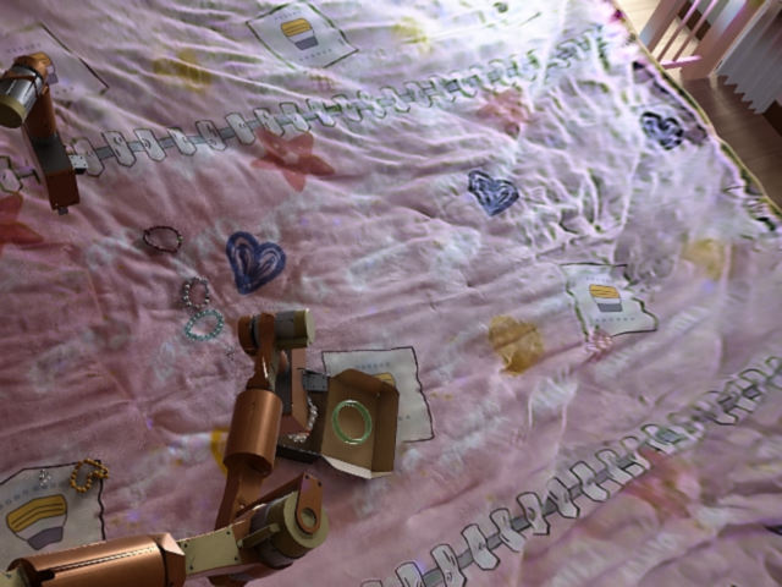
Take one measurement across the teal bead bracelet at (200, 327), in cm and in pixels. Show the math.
True size ≈ 7.6 cm
Endpoints: (185, 335), (222, 317)
Apparent size = √((222 - 185)² + (335 - 317)²) = 41 px
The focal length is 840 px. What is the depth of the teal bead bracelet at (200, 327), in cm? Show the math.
Depth = focal length × true size / apparent size = 840 × 7.6 / 41 = 155.7 cm
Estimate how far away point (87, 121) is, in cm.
162.3
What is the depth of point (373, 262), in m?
1.66
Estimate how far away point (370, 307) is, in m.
1.59
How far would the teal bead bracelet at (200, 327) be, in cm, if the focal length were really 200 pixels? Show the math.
Depth = focal length × true size / apparent size = 200 × 7.6 / 41 = 37.1 cm
